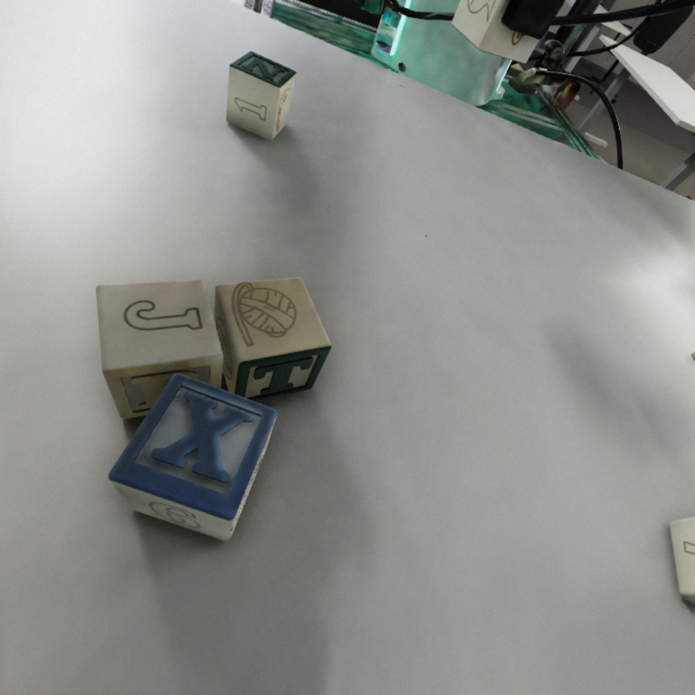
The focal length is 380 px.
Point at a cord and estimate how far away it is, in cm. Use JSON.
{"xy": [578, 79], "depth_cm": 52.5}
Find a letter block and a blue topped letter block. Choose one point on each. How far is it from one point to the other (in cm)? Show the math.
Letter block: at (269, 327), depth ~ 12.0 cm
Blue topped letter block: at (206, 449), depth ~ 9.3 cm
Difference in the image plane ~ 3.3 cm
Depth difference = 12.0 - 9.3 = 2.7 cm
Total distance = sqrt(difference in the image plane**2 + depth difference**2) = sqrt(3.3**2 + 2.7**2) = 4.3 cm
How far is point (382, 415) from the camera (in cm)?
15.0
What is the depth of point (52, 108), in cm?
19.3
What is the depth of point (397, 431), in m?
0.148
